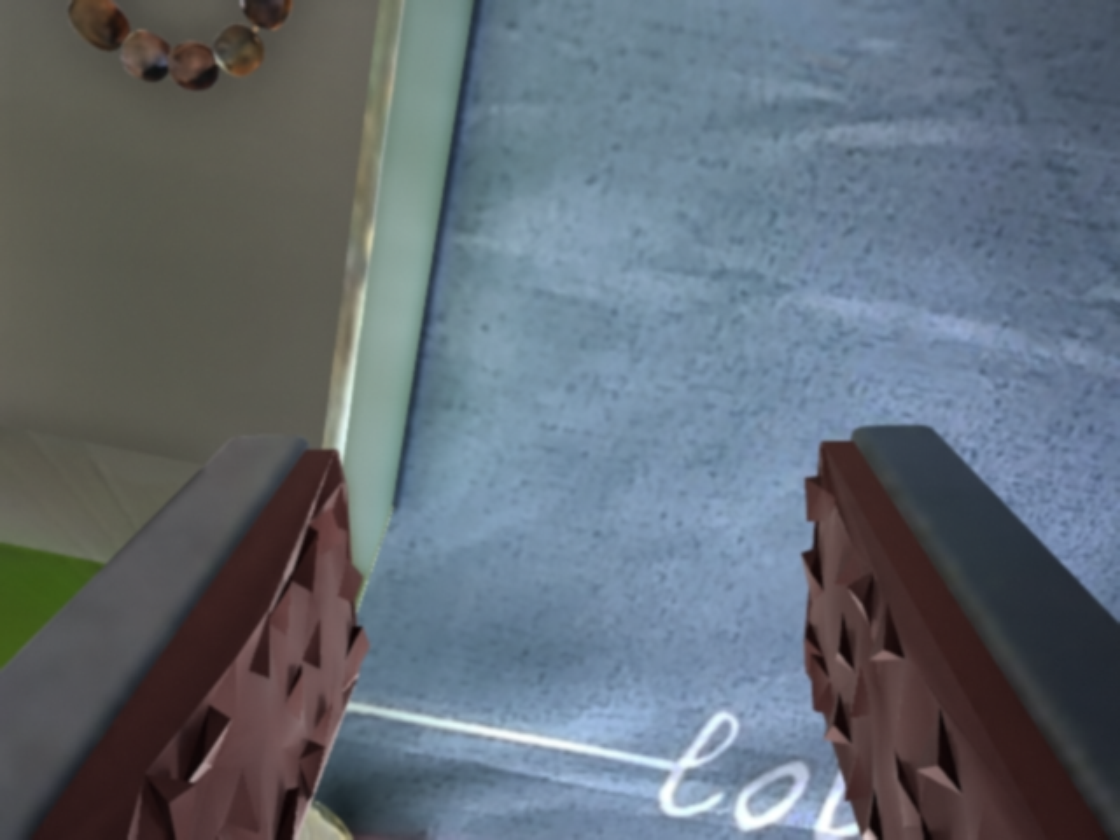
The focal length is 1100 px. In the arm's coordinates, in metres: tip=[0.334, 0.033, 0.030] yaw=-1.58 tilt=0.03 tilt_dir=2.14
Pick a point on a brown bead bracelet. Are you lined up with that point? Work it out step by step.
Brown bead bracelet: pixel (237, 56)
Going straight down, the gripper lands at: (605, 236)
Offset right in the picture ~ -0.054 m
Offset up in the picture ~ 0.030 m
Picture right, in the arm's axes = (cos(yaw), sin(yaw)) = (cos(-1.58), sin(-1.58)) = (-0.009, -1.000)
Picture up, in the arm's axes = (-sin(yaw), cos(yaw)) = (1.000, -0.009)
Move = offset right * picture right + offset up * picture up = -0.054 * (-0.009, -1.000) + 0.030 * (1.000, -0.009) = (0.030, 0.054) m
Goal = tip + move = (0.334, 0.033) + (0.030, 0.054) = (0.364, 0.087) m
Distance to move = sqrt(0.030**2 + 0.054**2) = 0.062 m
Lined up (within 0.02 m)? 0.062 >= 0.02, so no
